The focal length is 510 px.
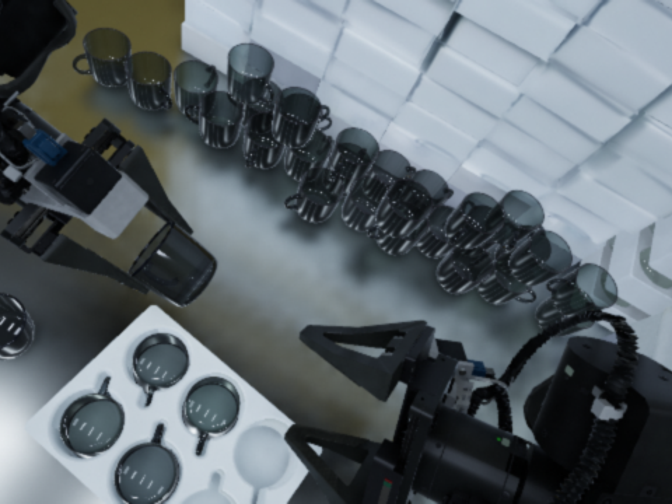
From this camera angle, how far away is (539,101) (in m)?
0.506

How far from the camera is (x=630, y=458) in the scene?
0.237m

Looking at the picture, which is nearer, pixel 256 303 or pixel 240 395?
pixel 240 395

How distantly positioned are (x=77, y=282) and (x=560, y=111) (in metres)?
0.520

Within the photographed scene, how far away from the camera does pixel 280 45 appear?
605 millimetres

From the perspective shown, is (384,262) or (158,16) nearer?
(384,262)

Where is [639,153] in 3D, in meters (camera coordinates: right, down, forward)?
(0.300, -0.098, 0.508)

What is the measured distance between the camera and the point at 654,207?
540 millimetres

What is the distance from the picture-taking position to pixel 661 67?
43.4 cm

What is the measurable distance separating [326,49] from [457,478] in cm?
47.0

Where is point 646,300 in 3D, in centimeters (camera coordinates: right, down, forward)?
(36.6, 5.7, 60.7)

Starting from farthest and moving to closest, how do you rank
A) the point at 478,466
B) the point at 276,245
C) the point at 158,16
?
the point at 158,16, the point at 276,245, the point at 478,466

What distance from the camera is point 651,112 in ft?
1.552

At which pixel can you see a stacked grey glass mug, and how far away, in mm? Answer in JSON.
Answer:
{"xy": [479, 223], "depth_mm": 620}

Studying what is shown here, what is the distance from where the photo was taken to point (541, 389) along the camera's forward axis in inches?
12.79

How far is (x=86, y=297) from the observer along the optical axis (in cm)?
51.7

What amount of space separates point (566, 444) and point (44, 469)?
431mm

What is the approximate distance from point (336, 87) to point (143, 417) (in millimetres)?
427
